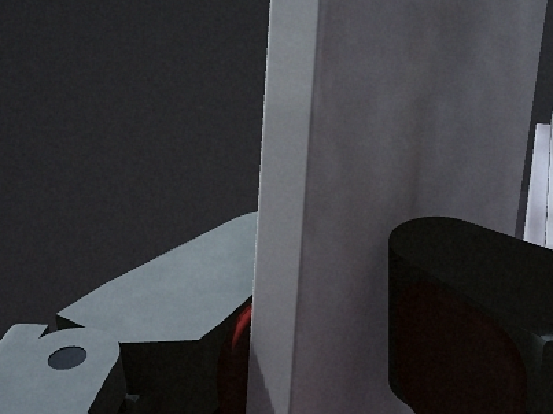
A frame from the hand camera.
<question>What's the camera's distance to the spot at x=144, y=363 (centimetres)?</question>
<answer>14.5 cm</answer>
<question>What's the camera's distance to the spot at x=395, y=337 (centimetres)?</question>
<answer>16.7 cm</answer>
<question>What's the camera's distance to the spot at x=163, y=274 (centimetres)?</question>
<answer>16.1 cm</answer>
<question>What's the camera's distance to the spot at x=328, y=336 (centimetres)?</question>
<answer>15.7 cm</answer>
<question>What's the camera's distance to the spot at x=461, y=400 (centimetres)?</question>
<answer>15.6 cm</answer>
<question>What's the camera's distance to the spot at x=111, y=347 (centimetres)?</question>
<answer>14.0 cm</answer>
